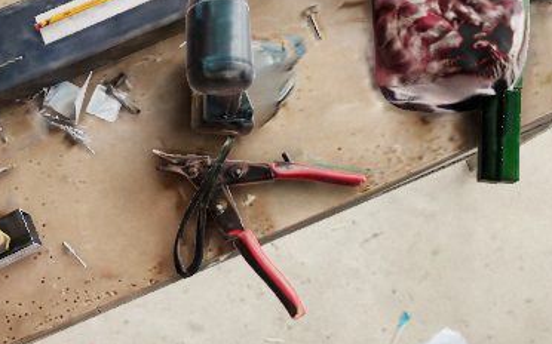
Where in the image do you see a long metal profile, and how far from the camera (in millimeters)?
(24, 233), 828 millimeters

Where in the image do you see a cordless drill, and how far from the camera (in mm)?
[226,60], 660 mm

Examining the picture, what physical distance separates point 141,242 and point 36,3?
1.069 feet

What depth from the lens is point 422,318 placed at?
1735mm

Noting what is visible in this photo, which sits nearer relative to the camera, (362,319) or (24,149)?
(24,149)

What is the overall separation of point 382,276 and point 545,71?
89.9cm

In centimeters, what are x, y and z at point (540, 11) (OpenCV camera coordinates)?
(33.6, -20.6, 95.1)

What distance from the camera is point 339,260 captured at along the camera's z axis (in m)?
1.754

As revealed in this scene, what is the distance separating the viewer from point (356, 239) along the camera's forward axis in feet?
5.791

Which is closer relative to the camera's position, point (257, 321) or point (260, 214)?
point (260, 214)

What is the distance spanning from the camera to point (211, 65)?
2.161 ft

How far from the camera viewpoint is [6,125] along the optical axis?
0.897 meters

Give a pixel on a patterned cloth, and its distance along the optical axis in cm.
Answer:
(420, 63), 90.3 cm

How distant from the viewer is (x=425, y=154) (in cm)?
90.8

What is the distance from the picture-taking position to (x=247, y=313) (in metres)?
1.722

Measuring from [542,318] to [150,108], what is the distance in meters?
1.202

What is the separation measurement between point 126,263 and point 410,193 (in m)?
1.050

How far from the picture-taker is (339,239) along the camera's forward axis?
1.764 metres

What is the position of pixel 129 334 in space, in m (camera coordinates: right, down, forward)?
(-0.340, 0.377, 1.702)

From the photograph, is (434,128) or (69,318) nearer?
(69,318)
